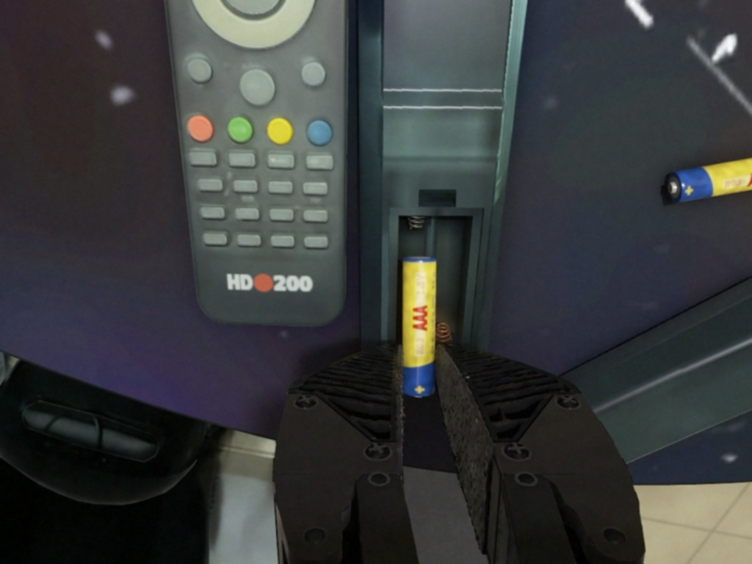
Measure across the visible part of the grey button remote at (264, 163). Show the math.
True size ~ 4.8 cm
Opposite edges: (182, 163), (347, 163)
Size in pixels = 347 - 182 = 165 px
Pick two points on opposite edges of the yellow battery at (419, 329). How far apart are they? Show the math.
True size ~ 4.4 cm
Opposite edges: (419, 256), (419, 397)
Size in pixels = 397 - 256 = 141 px
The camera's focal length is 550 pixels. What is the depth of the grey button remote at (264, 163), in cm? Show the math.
Depth = focal length * true size / size in pixels = 550 * 4.8 / 165 = 16.0 cm
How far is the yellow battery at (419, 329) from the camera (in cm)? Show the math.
Depth = focal length * true size / size in pixels = 550 * 4.4 / 141 = 17.2 cm
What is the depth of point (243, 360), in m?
0.223
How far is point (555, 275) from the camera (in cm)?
20.6
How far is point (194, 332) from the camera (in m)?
0.217
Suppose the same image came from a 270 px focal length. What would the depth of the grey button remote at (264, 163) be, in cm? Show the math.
Depth = focal length * true size / size in pixels = 270 * 4.8 / 165 = 7.9 cm
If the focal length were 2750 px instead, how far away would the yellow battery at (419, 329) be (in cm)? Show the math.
Depth = focal length * true size / size in pixels = 2750 * 4.4 / 141 = 85.8 cm
